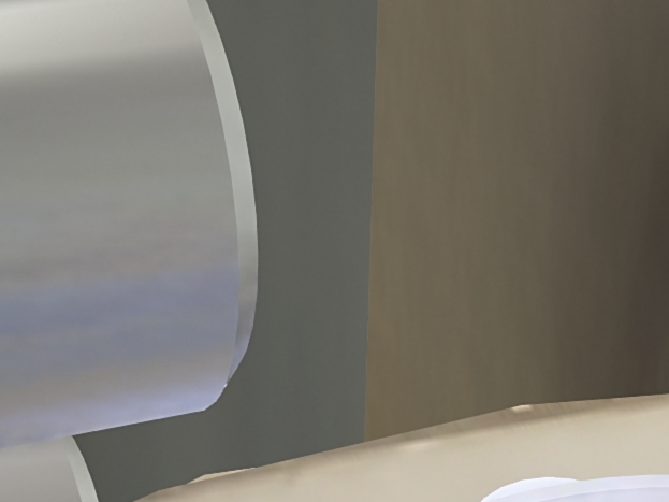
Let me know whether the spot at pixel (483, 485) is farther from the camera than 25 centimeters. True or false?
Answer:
True
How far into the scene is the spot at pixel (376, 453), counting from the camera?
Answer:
61.2 centimeters
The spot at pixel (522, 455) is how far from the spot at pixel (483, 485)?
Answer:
0.8 centimeters
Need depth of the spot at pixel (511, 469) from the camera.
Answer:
61.0 centimeters
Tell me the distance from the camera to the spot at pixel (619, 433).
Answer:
61.7 centimeters
